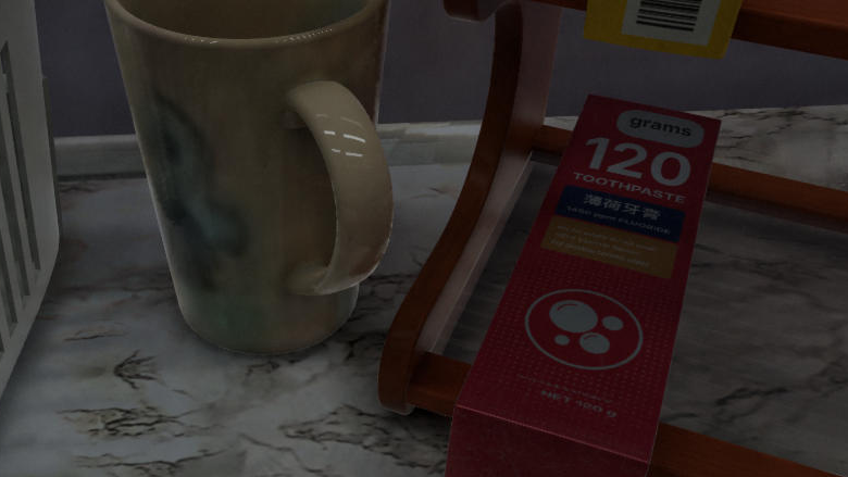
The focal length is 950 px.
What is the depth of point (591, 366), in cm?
28.2
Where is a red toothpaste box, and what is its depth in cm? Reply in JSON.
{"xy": [562, 436], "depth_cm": 26.2}
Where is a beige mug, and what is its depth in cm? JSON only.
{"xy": [294, 163], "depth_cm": 30.9}
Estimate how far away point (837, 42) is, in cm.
24.3
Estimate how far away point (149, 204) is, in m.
0.450
